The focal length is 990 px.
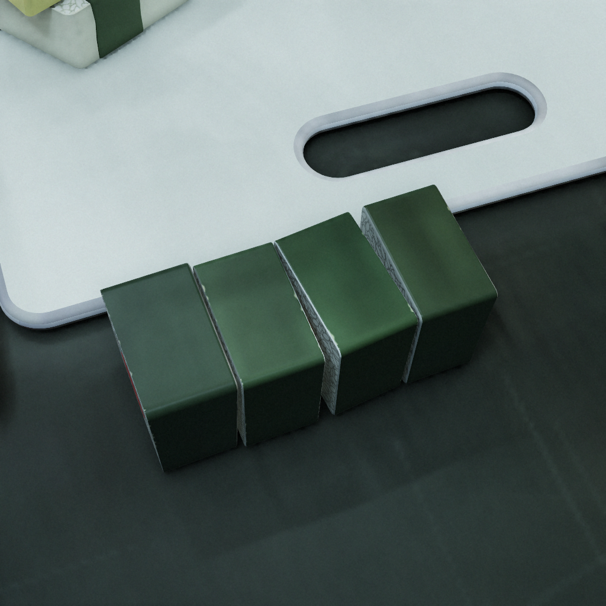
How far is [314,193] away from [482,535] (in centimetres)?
11.2

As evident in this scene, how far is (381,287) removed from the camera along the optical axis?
248 millimetres

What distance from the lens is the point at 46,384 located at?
273 mm

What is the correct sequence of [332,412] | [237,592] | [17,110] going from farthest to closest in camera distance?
[17,110]
[332,412]
[237,592]

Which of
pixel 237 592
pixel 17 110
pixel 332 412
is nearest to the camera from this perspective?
pixel 237 592

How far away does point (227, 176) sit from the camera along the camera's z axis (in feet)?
0.993

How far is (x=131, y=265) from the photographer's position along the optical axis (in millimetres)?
285

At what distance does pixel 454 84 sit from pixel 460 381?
10.5 cm

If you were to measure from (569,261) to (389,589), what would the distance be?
0.379 ft

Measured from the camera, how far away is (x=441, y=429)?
27.0cm

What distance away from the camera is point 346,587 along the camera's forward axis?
24.8 cm

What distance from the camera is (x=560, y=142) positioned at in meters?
0.314

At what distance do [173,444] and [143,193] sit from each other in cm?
8.7

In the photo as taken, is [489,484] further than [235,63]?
No

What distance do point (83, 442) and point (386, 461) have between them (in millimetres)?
81

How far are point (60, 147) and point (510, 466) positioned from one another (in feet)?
0.541

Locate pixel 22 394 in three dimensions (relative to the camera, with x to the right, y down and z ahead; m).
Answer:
(-0.077, 0.025, 0.271)

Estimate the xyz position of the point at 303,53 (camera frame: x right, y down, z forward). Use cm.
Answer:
(0.0, -8.3, 33.0)

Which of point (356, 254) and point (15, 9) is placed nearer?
point (356, 254)

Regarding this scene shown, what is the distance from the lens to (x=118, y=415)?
0.269 meters

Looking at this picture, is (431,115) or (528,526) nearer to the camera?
(528,526)

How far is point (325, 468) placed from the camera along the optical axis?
0.864 feet

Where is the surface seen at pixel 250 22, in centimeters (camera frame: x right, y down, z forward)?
(-1.8, -9.5, 33.6)
